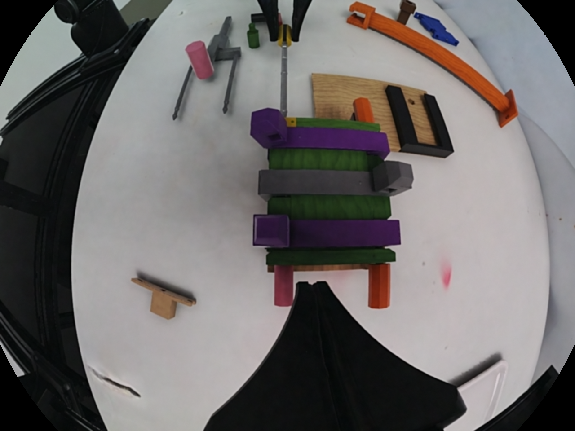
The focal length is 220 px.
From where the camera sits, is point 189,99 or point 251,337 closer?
point 251,337

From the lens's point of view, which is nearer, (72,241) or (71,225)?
(72,241)

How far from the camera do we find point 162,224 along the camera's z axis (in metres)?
0.172

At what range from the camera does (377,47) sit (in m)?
0.222

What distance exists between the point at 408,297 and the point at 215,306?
16.4 cm

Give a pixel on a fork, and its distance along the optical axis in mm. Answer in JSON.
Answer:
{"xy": [201, 65], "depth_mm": 161}

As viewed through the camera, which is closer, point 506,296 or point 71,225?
point 506,296

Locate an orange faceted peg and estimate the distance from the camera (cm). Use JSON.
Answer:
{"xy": [362, 106], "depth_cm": 12.4}

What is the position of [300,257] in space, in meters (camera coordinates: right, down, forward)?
(0.006, 0.020, 0.104)

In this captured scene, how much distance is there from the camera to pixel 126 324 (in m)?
0.152

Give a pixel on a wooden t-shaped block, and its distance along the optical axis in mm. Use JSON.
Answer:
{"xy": [161, 300], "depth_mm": 148}

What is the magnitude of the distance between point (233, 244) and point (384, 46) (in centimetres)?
33.0

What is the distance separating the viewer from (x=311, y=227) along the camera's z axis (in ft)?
0.346

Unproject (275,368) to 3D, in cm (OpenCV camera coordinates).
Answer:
(-0.3, 3.4, 4.0)

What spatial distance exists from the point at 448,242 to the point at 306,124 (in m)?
0.174

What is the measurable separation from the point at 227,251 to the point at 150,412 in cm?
21.5

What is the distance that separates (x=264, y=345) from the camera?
0.153m

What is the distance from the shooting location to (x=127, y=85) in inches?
8.27

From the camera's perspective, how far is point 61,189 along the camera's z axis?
8.57 inches

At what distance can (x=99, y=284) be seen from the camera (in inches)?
6.25

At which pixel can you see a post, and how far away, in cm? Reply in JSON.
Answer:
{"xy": [421, 42], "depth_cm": 20.2}
